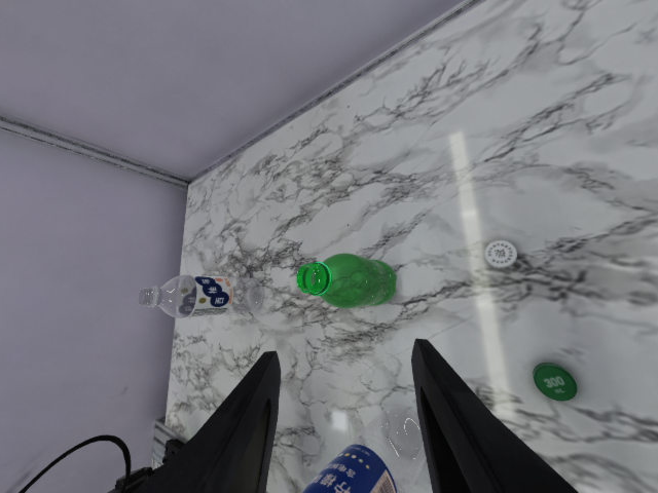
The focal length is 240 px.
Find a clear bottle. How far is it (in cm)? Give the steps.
Pixel: (210, 292)
Opposite edges: (200, 276), (200, 316)
Size in pixels = 316 - 276 = 40 px
True size: about 6.5 cm
Distance = focal length * true size / size in pixels = 240 * 6.5 / 40 = 39.0 cm
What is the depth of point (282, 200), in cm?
49.8
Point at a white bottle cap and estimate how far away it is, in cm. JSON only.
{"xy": [495, 254], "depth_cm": 25.9}
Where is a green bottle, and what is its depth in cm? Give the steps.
Pixel: (343, 281)
Opposite edges: (346, 252), (346, 309)
Size in pixels = 309 - 252 = 57 px
True size: about 5.9 cm
Distance = focal length * true size / size in pixels = 240 * 5.9 / 57 = 24.8 cm
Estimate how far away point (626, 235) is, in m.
0.214
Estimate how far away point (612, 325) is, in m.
0.211
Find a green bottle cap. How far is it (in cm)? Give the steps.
Pixel: (547, 374)
Opposite edges: (547, 396), (562, 366)
Size in pixels = sqrt((562 - 547)^2 + (396 - 366)^2) = 34 px
True size: about 3.0 cm
Distance = focal length * true size / size in pixels = 240 * 3.0 / 34 = 21.2 cm
